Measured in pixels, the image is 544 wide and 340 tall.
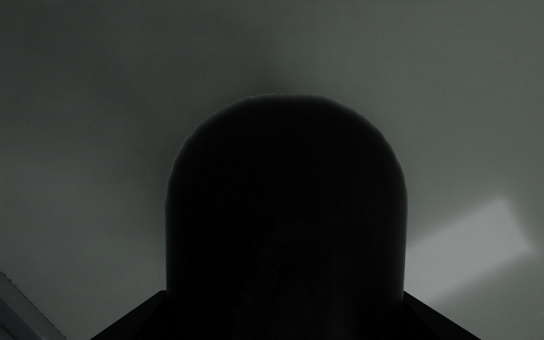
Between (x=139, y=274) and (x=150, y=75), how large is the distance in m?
0.085

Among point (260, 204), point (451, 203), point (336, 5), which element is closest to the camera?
point (260, 204)

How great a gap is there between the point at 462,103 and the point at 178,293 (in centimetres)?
12.0

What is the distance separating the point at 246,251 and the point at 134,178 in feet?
0.301

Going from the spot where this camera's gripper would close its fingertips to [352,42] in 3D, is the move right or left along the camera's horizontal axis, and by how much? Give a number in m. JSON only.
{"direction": "right", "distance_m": 0.026}

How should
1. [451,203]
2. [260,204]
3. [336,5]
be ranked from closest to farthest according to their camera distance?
1. [260,204]
2. [336,5]
3. [451,203]

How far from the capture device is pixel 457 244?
15.1 cm

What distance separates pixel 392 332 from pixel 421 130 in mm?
83

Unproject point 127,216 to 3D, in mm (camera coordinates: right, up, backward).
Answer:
(-60, -19, -149)

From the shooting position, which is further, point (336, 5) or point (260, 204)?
point (336, 5)

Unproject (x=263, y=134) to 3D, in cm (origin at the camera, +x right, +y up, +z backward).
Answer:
(-0.2, 0.7, -7.1)

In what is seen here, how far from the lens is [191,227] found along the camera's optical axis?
0.238 feet

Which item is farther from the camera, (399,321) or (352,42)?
(352,42)

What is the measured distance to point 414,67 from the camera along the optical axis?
0.429 ft

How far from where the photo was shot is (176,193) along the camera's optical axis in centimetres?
7.6

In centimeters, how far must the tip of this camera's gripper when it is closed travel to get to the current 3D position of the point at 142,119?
8.6

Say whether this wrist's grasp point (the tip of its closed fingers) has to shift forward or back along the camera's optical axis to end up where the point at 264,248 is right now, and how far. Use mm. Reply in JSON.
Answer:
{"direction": "back", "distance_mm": 30}

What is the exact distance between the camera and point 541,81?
0.132m

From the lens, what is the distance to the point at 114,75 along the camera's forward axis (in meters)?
0.133

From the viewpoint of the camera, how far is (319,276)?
0.069m

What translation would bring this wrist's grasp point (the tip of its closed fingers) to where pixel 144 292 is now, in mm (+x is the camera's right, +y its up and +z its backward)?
(-59, -18, -62)

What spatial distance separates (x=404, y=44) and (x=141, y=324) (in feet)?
0.394

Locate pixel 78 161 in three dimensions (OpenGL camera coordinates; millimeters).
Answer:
(-77, 3, -142)

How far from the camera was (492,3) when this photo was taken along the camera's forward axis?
12.4cm

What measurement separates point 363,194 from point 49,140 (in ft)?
0.417

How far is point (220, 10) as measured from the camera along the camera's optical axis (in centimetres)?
12.6
